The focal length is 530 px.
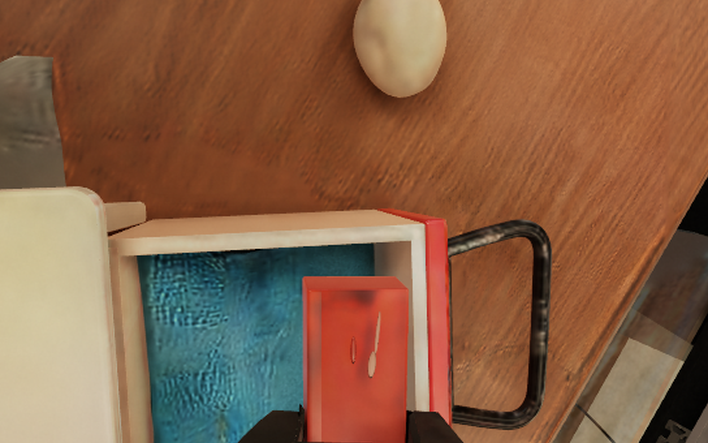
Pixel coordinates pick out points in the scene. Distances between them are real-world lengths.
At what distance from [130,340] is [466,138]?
0.19 m

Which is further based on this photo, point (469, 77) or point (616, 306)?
point (616, 306)

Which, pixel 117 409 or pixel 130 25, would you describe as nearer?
pixel 117 409

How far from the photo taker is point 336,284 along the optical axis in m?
0.14

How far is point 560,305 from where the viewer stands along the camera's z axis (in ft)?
0.99

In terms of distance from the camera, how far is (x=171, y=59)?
25.5 centimetres

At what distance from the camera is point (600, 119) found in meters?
0.30

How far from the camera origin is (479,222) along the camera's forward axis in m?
0.29

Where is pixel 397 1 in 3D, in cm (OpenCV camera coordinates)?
(1.9, -9.8, 23.8)

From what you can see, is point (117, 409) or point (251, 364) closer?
point (117, 409)

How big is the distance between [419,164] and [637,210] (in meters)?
0.13

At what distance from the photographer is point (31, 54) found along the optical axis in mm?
244

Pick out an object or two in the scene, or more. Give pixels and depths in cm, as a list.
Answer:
- beige egg (392, 22): 23.8 cm

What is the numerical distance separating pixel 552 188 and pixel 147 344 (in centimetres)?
22.0

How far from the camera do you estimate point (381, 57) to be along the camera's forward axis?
242 millimetres

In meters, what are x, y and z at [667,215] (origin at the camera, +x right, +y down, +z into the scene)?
(0.177, -0.003, 0.308)

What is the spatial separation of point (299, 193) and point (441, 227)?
98 mm

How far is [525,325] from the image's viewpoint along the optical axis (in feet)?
0.98
